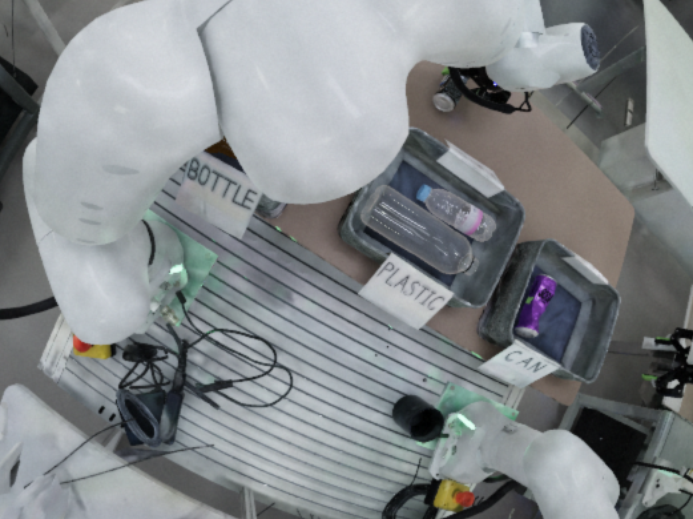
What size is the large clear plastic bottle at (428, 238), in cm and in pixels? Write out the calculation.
Actual size ≈ 23.4 cm
Opposite edges: (368, 199), (476, 270)
Size in the image = √((476 − 368)² + (270 − 199)²) = 129 px
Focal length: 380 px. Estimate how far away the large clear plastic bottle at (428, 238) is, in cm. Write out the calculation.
Depth = focal length × actual size / size in the image = 380 × 23.4 / 129 = 68.9 cm
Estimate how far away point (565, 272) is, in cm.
77.3
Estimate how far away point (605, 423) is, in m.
1.547
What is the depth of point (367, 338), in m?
0.792
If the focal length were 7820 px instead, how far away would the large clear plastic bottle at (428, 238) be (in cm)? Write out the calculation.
Depth = focal length × actual size / size in the image = 7820 × 23.4 / 129 = 1418.5 cm
